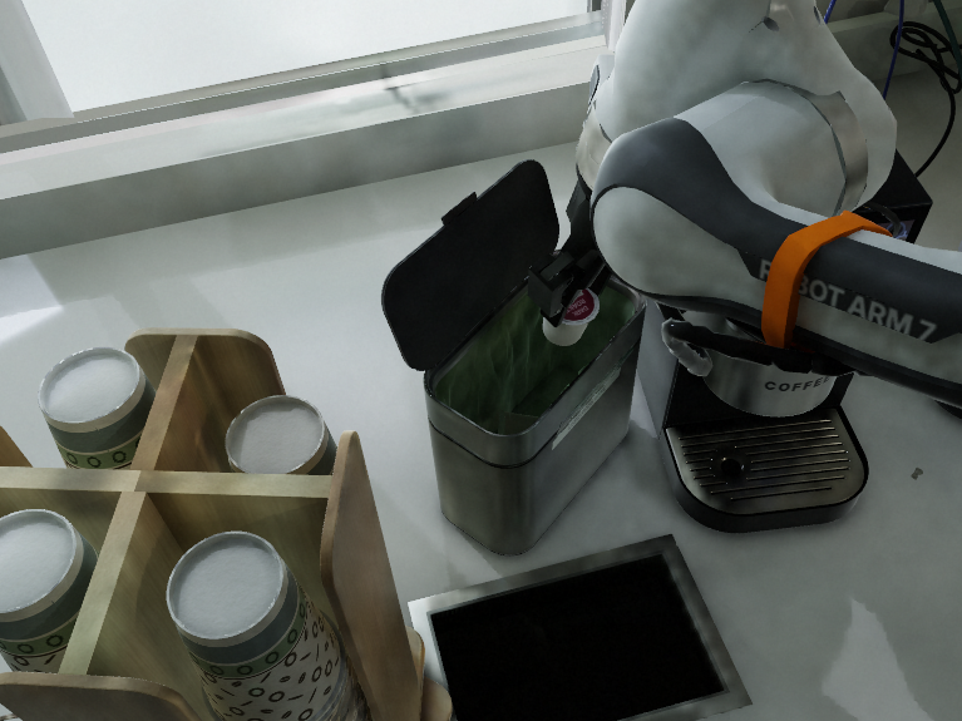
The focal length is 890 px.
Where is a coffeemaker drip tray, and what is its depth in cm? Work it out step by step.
Pixel: (760, 478)
Opposite edges: (671, 483), (867, 460)
Size in pixels = √((867 − 671)² + (483 − 460)²) = 197 px
Real size ≈ 21.0 cm
Depth = focal length × real size ÷ size in pixels = 890 × 21.0 ÷ 197 = 94.9 cm
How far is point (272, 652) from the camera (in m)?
0.454
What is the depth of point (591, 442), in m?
0.936
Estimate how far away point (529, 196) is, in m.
0.865
